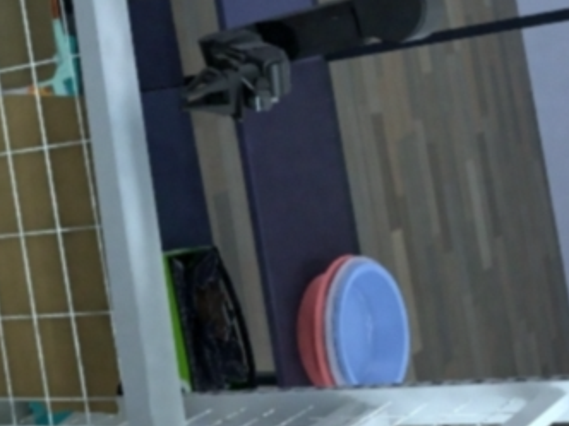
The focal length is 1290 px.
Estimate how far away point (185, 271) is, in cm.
342.5
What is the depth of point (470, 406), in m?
1.819
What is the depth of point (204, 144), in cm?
397.1
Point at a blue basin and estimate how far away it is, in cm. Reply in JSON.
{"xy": [384, 355], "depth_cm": 330.6}
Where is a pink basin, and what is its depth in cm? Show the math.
Location: (311, 339)
Edge pixels: (312, 383), (327, 268)
Size in pixels = sqrt((327 - 312)^2 + (383 - 268)^2) = 116 px
Physical size ≈ 28.2 cm
Distance from the camera = focal length * physical size / size in pixels = 1290 * 28.2 / 116 = 313.6 cm
